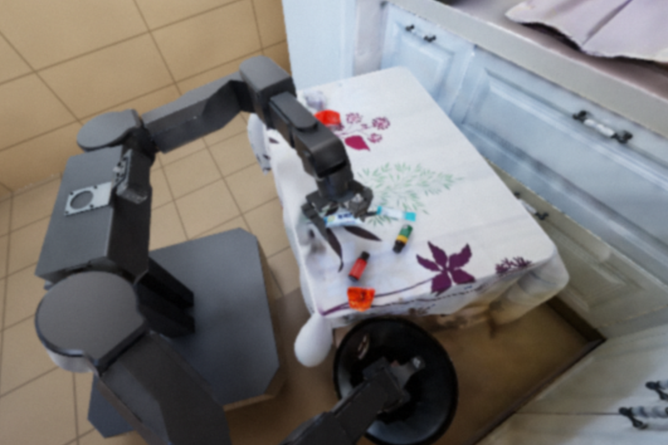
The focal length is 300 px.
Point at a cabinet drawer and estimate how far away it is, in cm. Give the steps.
Position in the image: (606, 180)
Edges: (559, 209), (625, 117)
Size in the image = √((625 − 559)² + (209 − 117)²) = 113 px
True size ≈ 31.3 cm
Distance from the camera = focal length × true size / size in the image = 300 × 31.3 / 113 = 83.1 cm
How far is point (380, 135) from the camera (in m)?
0.91
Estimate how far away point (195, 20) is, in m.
1.65
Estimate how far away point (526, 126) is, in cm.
89.6
